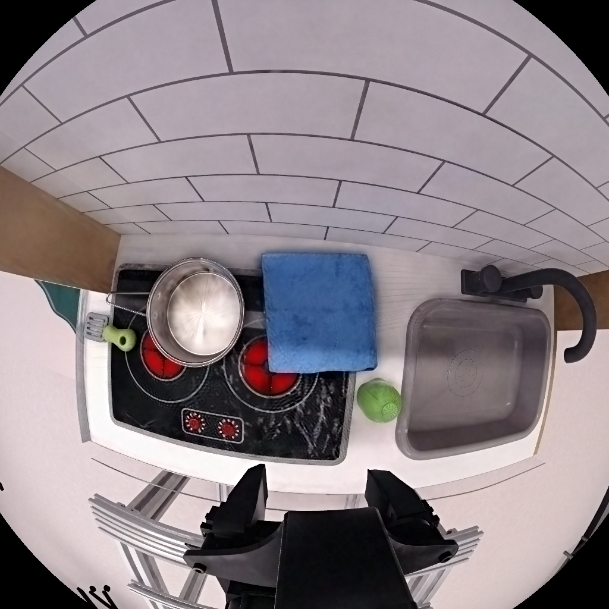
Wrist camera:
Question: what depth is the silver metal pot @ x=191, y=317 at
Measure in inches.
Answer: Around 9.2 in

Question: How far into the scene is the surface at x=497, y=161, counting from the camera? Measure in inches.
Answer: Around 3.4 in

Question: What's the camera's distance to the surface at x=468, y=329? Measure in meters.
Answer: Around 0.293 m

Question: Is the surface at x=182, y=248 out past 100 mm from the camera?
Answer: Yes

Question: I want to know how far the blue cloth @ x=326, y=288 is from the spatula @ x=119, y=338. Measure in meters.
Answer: Around 0.222 m

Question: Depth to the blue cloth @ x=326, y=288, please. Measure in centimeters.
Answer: Around 23.2 cm

